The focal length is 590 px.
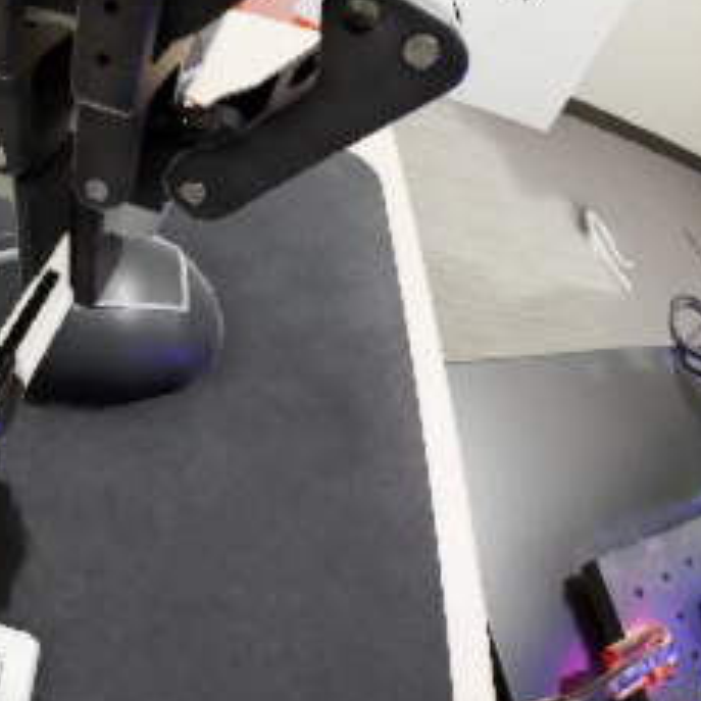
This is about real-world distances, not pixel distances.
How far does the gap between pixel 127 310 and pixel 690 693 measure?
0.331 metres

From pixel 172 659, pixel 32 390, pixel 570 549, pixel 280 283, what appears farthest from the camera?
pixel 570 549

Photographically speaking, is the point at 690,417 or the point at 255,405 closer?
the point at 255,405

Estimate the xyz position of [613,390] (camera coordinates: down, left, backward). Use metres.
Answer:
(0.033, -0.184, -0.390)

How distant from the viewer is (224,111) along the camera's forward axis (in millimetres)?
106

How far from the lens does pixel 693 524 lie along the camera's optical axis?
0.314 meters

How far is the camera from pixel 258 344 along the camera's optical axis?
25.7 cm

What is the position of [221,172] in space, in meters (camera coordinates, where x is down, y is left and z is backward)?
(-0.030, 0.022, -0.096)

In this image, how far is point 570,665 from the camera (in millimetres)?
263

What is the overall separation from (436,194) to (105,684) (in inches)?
67.04

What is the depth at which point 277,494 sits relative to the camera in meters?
0.222

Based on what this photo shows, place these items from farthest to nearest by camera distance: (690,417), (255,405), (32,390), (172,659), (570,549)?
1. (690,417)
2. (570,549)
3. (255,405)
4. (32,390)
5. (172,659)

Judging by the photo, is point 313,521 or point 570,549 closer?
point 313,521

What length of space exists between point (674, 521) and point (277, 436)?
0.276m

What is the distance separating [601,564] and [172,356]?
0.231 meters

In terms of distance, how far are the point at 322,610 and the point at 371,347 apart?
0.410 ft

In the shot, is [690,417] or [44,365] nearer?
[44,365]

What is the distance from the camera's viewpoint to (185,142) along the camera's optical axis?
0.325 ft

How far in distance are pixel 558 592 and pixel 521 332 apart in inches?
50.74

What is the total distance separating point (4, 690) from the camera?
13.1 centimetres

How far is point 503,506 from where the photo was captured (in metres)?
0.304

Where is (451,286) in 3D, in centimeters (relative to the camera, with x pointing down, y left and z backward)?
(-16.2, -26.1, -151.3)

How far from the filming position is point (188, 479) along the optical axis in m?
0.211
